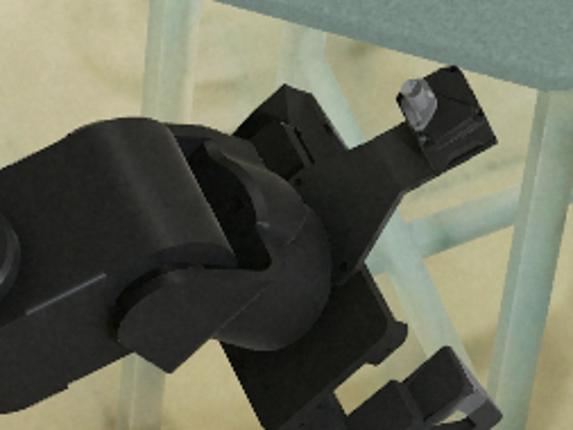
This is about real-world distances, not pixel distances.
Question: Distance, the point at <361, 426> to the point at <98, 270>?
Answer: My estimate is 14 centimetres.

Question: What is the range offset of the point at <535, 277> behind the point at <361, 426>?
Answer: The point at <535, 277> is farther by 77 centimetres.

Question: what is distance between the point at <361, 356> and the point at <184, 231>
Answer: 10 centimetres or so.

